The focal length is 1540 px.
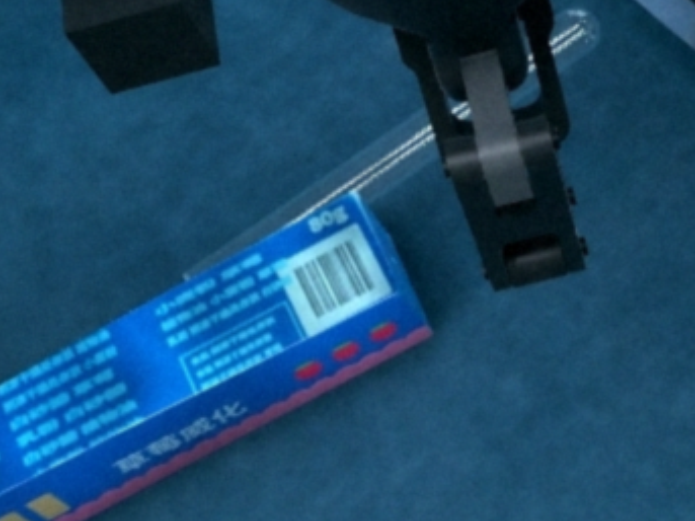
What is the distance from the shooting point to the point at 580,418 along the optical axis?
581 mm

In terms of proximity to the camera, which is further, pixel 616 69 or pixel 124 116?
pixel 124 116

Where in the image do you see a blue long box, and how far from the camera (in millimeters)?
(177, 408), 572 millimeters

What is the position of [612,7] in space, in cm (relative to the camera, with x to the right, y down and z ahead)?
(11.1, -10.6, 63.9)

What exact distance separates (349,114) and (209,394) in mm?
147

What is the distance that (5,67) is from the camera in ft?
2.320

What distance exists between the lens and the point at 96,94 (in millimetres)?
690

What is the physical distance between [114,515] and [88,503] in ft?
0.050

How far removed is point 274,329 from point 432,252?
8.4 centimetres

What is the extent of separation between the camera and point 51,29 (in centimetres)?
70.8

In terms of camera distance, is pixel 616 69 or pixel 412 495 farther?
pixel 616 69

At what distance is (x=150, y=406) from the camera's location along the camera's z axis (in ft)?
1.876

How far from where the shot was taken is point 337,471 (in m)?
0.599

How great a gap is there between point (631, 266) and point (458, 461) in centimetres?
10.1

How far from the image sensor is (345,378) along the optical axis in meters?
0.607

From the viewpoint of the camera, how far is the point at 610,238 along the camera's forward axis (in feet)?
1.981

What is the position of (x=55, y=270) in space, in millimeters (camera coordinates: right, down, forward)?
(-124, 4, 663)

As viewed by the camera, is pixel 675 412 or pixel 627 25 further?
pixel 627 25
